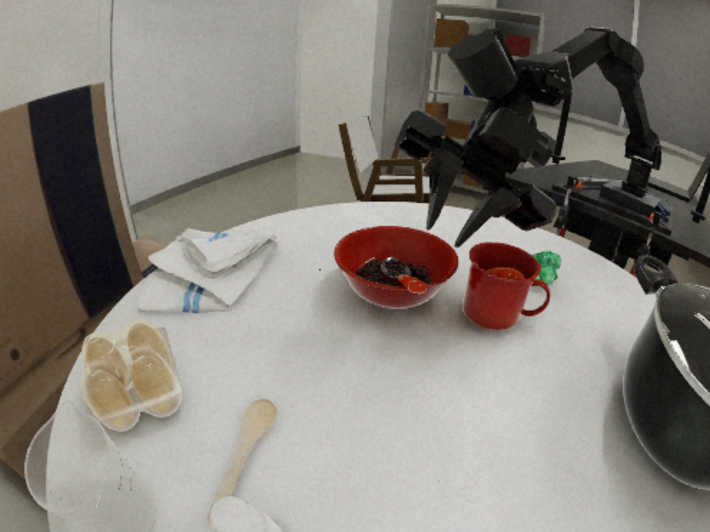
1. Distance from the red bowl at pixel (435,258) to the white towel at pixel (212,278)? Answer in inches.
12.7
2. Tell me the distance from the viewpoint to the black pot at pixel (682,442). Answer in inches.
6.2
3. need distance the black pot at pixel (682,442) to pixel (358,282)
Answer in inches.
14.9
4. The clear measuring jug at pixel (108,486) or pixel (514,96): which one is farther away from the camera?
pixel (514,96)
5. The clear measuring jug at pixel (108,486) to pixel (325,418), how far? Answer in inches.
7.7
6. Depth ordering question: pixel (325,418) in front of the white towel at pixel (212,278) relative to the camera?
Yes
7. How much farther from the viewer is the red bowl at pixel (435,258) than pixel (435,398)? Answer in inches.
6.5
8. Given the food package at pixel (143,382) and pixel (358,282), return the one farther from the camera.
pixel (358,282)
